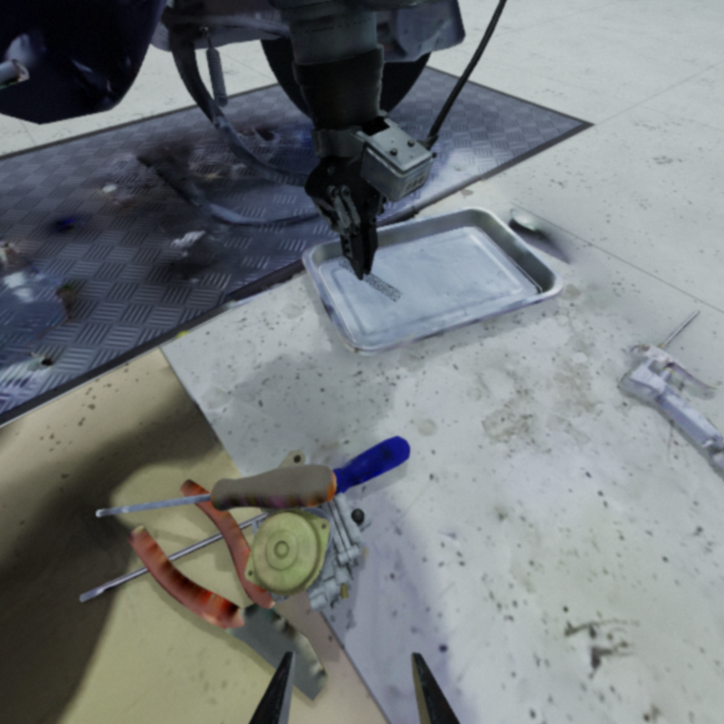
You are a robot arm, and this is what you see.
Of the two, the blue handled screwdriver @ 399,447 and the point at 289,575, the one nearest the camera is the point at 289,575.
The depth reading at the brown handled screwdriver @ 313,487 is twenty-four centimetres.
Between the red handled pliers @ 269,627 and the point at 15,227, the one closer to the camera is the red handled pliers @ 269,627.
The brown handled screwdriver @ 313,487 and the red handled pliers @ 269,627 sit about twelve centimetres from each other.
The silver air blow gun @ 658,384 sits thirty-nine centimetres from the camera.
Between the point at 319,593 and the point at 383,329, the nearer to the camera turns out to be the point at 319,593.
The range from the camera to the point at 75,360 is forty-one centimetres.
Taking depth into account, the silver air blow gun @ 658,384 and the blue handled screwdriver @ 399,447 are twenty-nine centimetres apart.
